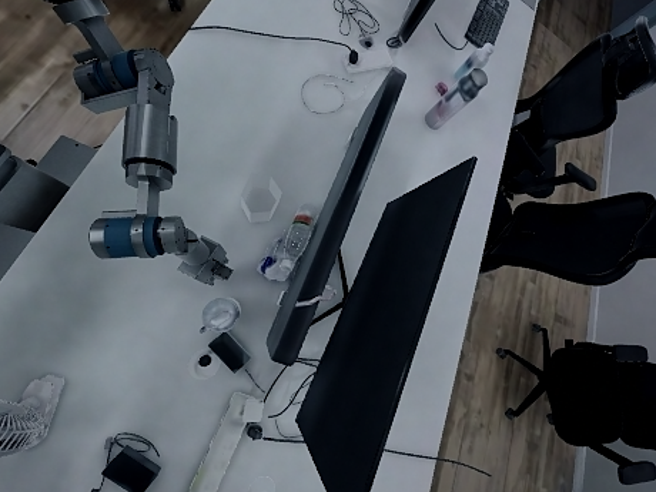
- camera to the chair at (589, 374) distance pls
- 1.468 metres
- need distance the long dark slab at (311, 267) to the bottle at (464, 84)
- 0.785 metres
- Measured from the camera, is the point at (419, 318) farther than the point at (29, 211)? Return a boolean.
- False
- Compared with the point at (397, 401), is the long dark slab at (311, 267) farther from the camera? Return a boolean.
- True
